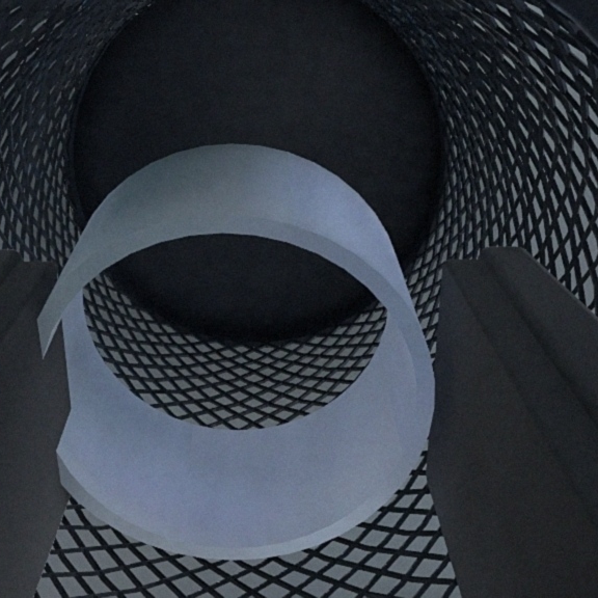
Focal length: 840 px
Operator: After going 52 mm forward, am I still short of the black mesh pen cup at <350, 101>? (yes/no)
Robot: Yes
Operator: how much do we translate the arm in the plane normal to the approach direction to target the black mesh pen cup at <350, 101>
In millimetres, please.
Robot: 17 mm right and 9 mm up
